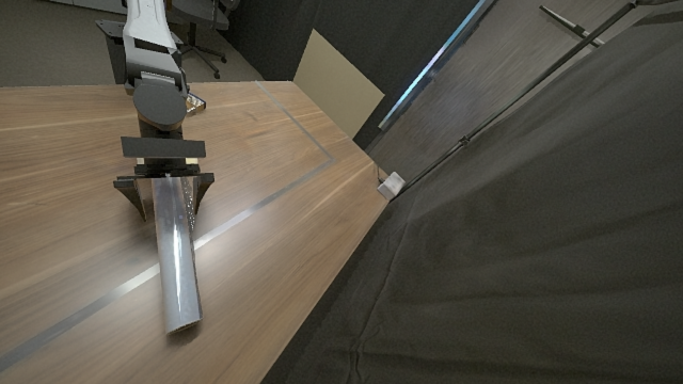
Is the separation between pixel (x=676, y=255) and the camera under 20 inches? -> Yes.
between the white electronic box at (x=392, y=189) and the long silver cylinder at (x=178, y=284) which is further from camera
Reply in plain English. -> The white electronic box is more distant.
Which of pixel (x=606, y=290) and pixel (x=562, y=105) is at the front, depth-wise? Reply in plain English. -> It's pixel (x=606, y=290).
Checking: how far is pixel (x=613, y=307) from my camera right now, in inches? Reply in plain English. -> Roughly 8.3 inches.
Estimate the true distance between pixel (x=562, y=105) and the white electronic box at (x=392, y=189). Answer in inches. Reply in plain English. -> Roughly 20.0 inches.
